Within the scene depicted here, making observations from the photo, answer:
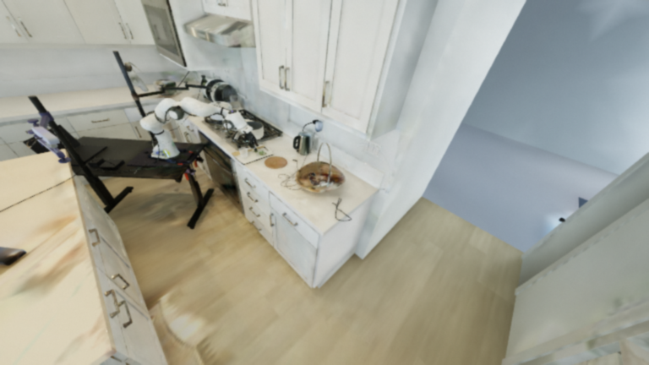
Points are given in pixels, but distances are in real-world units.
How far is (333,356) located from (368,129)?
1643 mm

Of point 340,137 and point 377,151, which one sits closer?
point 377,151

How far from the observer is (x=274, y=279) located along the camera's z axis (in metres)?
1.94

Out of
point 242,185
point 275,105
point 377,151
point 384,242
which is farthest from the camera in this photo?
point 384,242

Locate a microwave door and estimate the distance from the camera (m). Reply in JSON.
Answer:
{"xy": [157, 16], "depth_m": 1.881}

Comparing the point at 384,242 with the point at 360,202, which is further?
the point at 384,242

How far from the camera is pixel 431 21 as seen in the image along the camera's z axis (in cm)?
101.3

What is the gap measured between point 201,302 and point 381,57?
7.113ft

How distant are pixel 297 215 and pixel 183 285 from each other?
4.262 ft

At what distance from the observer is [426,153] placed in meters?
1.88

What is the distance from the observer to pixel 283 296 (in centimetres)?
183.0

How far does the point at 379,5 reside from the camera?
864mm

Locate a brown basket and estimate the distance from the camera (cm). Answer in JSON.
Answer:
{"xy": [303, 178], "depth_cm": 161.3}

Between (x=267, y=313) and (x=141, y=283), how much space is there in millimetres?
1131

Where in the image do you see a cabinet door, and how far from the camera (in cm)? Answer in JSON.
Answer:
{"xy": [267, 63], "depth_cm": 151.1}

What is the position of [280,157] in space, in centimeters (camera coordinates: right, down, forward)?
(-38.6, -22.1, 183.8)

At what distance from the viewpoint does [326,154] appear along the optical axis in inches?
74.44

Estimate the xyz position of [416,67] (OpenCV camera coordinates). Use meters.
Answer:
(0.503, -0.632, 1.136)

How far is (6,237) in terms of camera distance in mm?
1027

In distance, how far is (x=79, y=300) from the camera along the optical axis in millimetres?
855
